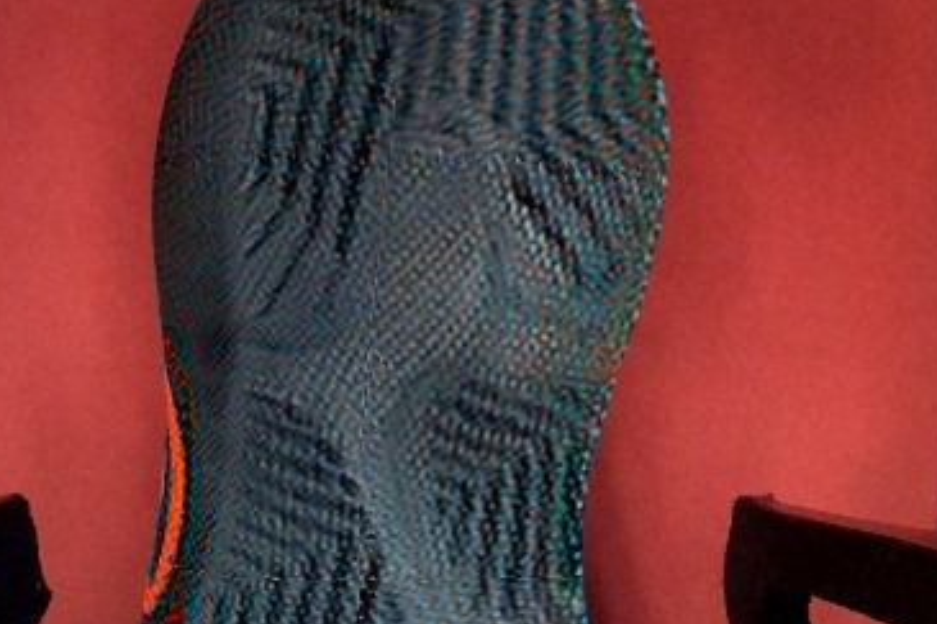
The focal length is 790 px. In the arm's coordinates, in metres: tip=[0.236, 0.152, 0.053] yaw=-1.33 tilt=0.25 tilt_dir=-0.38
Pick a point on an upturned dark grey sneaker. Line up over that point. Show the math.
Upturned dark grey sneaker: at (368, 283)
Spot straight below the gripper: (353, 475)
Error right in the image ≈ 0.003 m
Error up in the image ≈ 0.032 m
Image right, in the arm's axes = (cos(yaw), sin(yaw)) = (cos(-1.33), sin(-1.33)) = (0.238, -0.971)
Image up, in the arm's axes = (-sin(yaw), cos(yaw)) = (0.971, 0.238)
Move = error right × image right + error up × image up = 0.003 × (0.238, -0.971) + 0.032 × (0.971, 0.238) = (0.032, 0.005) m
Target = tip + move = (0.236, 0.152) + (0.032, 0.005) = (0.268, 0.157) m
Distance to move = √(0.032² + 0.005²) = 0.032 m
Already lined up (within 0.02 m)? 0.032 ≥ 0.02, so no
